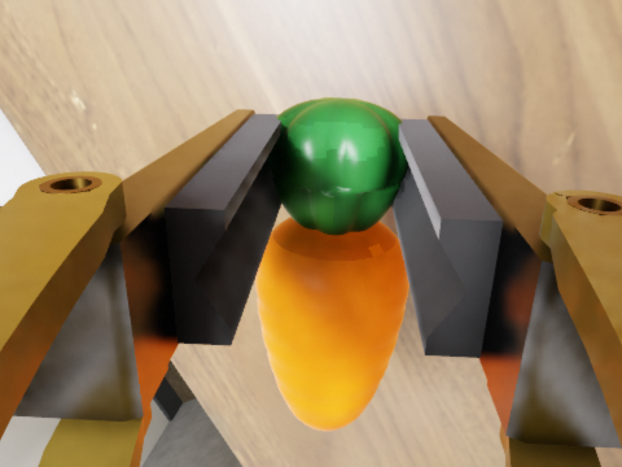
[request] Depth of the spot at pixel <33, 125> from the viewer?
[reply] around 9.0 inches
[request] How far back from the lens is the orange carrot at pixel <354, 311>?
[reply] around 4.7 inches
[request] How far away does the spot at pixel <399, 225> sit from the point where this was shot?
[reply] around 4.2 inches
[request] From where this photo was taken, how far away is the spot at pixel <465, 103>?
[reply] around 7.5 inches
